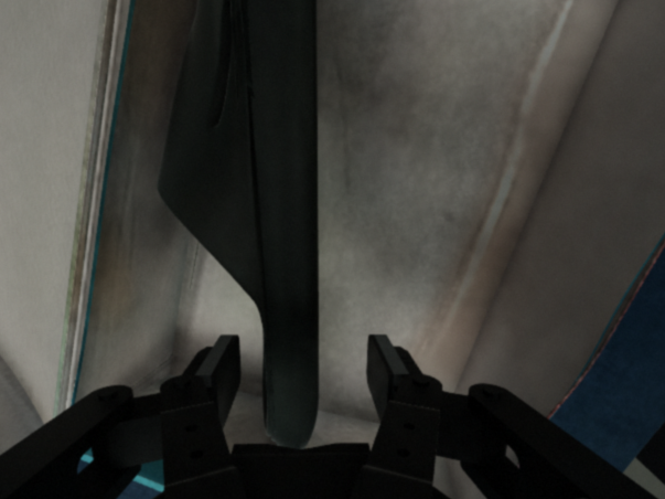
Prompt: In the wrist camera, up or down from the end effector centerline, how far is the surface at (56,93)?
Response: 4.1 inches up

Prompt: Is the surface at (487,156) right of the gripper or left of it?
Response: Right

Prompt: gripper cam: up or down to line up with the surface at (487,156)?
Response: Up

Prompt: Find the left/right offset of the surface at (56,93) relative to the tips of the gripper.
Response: 4.0 inches to the left

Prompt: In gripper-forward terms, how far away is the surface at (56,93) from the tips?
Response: 1.3 inches

